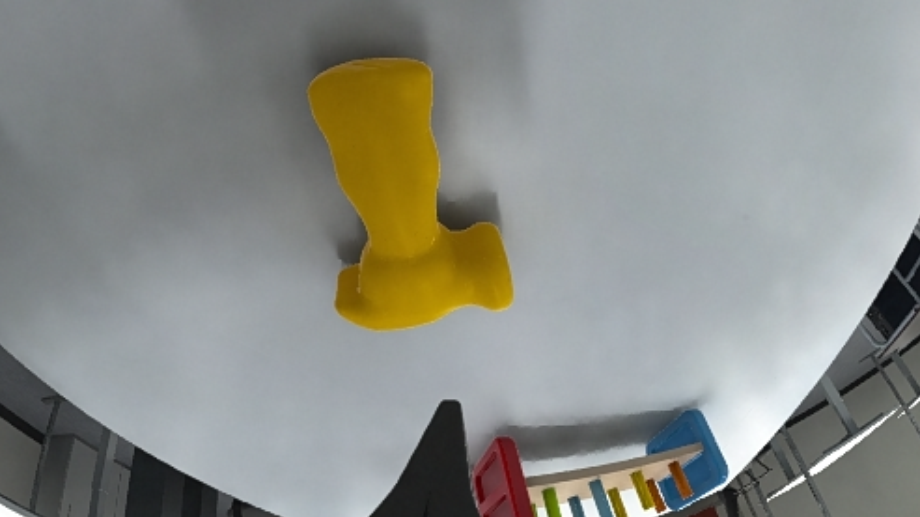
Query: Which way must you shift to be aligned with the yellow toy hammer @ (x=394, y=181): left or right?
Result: Left
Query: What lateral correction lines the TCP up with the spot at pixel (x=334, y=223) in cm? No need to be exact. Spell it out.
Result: Left by six centimetres
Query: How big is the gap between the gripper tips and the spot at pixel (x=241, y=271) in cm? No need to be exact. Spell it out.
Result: Fourteen centimetres
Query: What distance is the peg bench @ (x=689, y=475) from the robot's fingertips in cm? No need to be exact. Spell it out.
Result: Forty-four centimetres
